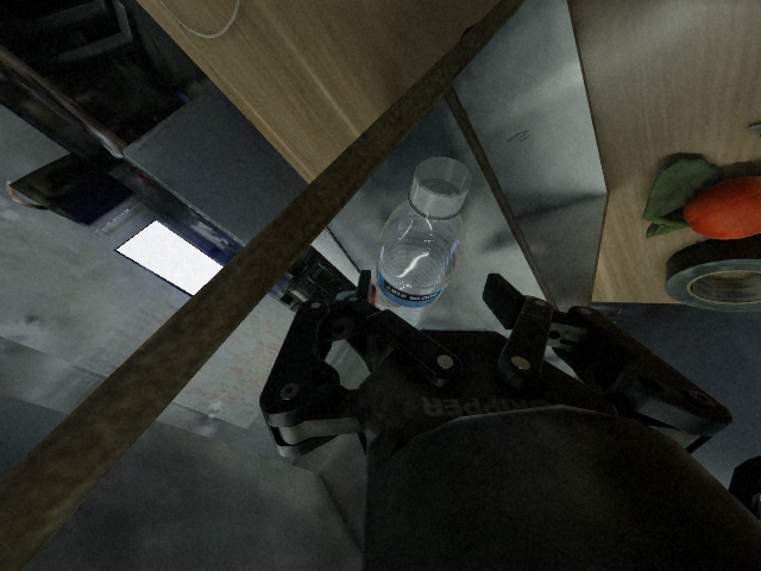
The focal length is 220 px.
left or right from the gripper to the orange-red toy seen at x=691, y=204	right
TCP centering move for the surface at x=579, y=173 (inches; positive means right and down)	11.0, -2.5
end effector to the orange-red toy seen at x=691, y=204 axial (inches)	6.4
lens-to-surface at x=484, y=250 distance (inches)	7.1
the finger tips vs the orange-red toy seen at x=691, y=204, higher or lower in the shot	lower
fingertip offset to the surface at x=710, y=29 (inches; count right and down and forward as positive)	11.6, -7.6, 6.5
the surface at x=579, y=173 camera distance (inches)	13.9
